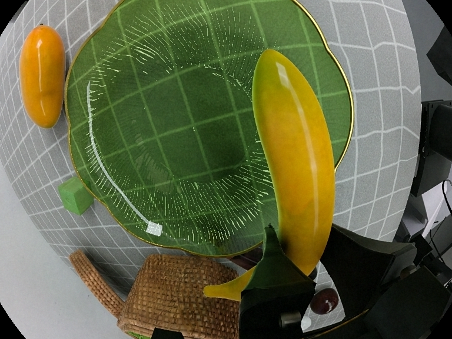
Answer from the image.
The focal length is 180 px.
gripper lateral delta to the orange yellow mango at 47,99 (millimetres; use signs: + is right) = -225
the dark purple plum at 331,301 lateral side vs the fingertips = right
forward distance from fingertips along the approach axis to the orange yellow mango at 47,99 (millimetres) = 17
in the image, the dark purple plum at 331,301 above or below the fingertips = below
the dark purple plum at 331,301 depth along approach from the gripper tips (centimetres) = 7.7
